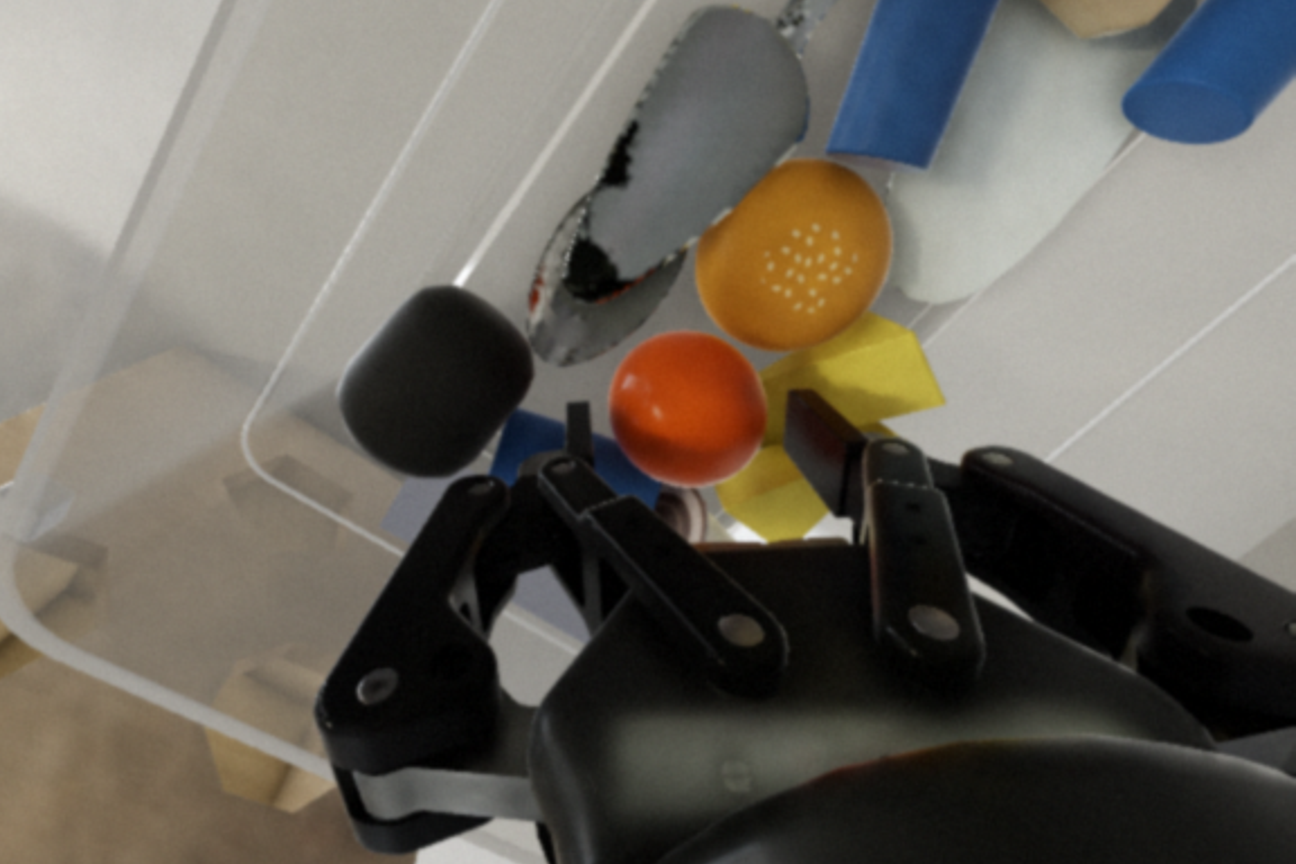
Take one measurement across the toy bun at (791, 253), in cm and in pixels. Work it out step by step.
Real span ≈ 5.4 cm
Edge pixels: (743, 200), (854, 321)
Apparent span = √((854 - 743)² + (321 - 200)²) = 164 px
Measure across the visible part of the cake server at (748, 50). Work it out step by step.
Real span ≈ 3.9 cm
Edge pixels: (690, 15), (807, 86)
Apparent span = √((807 - 690)² + (86 - 15)²) = 137 px
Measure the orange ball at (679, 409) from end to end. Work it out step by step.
Real span ≈ 4.7 cm
Edge pixels: (607, 409), (767, 409)
Apparent span = 767 - 607 = 160 px
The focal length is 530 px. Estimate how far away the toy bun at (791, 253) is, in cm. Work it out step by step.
Distance = focal length × real span / apparent span = 530 × 5.4 / 164 = 17.5 cm
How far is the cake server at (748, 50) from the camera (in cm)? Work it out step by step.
Distance = focal length × real span / apparent span = 530 × 3.9 / 137 = 15.1 cm
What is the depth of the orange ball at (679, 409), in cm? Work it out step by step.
Distance = focal length × real span / apparent span = 530 × 4.7 / 160 = 15.6 cm
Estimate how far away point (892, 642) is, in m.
0.070
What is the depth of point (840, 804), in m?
0.037
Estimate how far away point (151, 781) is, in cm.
10.2
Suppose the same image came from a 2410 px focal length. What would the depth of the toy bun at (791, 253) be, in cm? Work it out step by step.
Distance = focal length × real span / apparent span = 2410 × 5.4 / 164 = 79.4 cm
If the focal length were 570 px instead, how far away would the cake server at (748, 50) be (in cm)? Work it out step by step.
Distance = focal length × real span / apparent span = 570 × 3.9 / 137 = 16.2 cm
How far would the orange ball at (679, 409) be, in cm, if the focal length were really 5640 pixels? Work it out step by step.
Distance = focal length × real span / apparent span = 5640 × 4.7 / 160 = 165.7 cm
